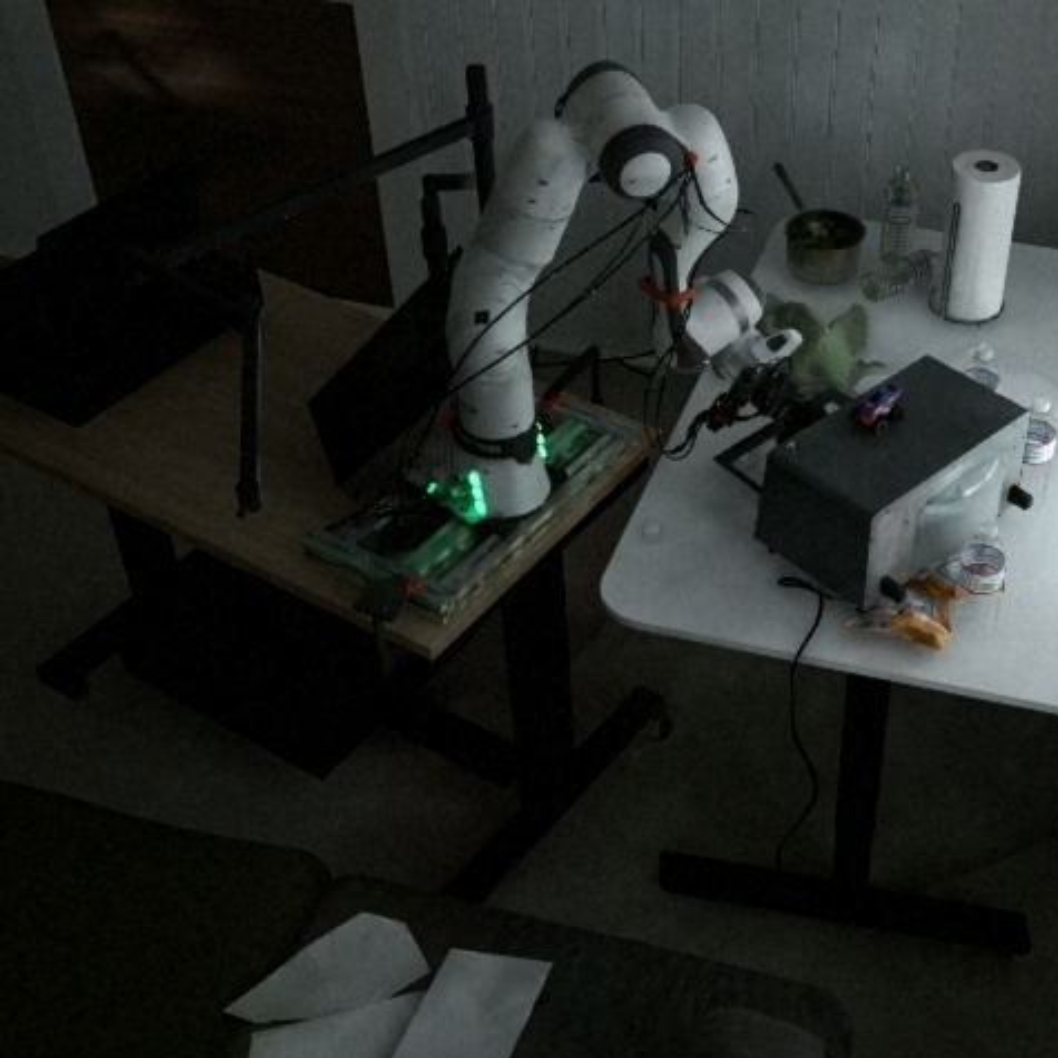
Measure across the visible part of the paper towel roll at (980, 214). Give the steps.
Physical size ≈ 29.3 cm
Edges: (967, 318), (988, 151)
Size in pixels = √((988 - 967)² + (318 - 151)²) = 168 px
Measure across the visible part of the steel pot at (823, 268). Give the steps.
Physical size ≈ 13.5 cm
Edges: (784, 227), (854, 217)
Size in pixels = √((854 - 784)² + (227 - 217)²) = 71 px
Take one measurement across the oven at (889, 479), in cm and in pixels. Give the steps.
Physical size ≈ 42.8 cm
Edges: (769, 552), (1017, 403)
Size in pixels = √((1017 - 769)² + (552 - 403)²) = 289 px
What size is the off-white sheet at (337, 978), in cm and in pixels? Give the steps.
Physical size ≈ 22.1 cm
Edges: (271, 1020), (409, 933)
Size in pixels = √((409 - 271)² + (1020 - 933)²) = 163 px
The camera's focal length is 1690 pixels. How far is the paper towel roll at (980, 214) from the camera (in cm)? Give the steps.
Distance from the camera = focal length × physical size / size in pixels = 1690 × 29.3 / 168 = 294.7 cm
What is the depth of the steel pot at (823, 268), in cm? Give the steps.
Distance from the camera = focal length × physical size / size in pixels = 1690 × 13.5 / 71 = 321.3 cm
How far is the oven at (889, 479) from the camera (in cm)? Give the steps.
Distance from the camera = focal length × physical size / size in pixels = 1690 × 42.8 / 289 = 250.3 cm
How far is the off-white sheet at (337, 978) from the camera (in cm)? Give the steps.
Distance from the camera = focal length × physical size / size in pixels = 1690 × 22.1 / 163 = 229.1 cm
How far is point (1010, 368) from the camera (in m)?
2.921
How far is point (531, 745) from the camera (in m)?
2.864
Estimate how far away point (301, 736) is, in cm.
297.4
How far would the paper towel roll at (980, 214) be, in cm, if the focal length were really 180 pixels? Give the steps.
Distance from the camera = focal length × physical size / size in pixels = 180 × 29.3 / 168 = 31.4 cm
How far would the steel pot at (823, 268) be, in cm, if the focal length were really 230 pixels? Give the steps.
Distance from the camera = focal length × physical size / size in pixels = 230 × 13.5 / 71 = 43.7 cm
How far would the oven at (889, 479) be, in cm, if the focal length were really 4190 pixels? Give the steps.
Distance from the camera = focal length × physical size / size in pixels = 4190 × 42.8 / 289 = 620.5 cm
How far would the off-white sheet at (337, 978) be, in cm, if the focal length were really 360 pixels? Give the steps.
Distance from the camera = focal length × physical size / size in pixels = 360 × 22.1 / 163 = 48.8 cm
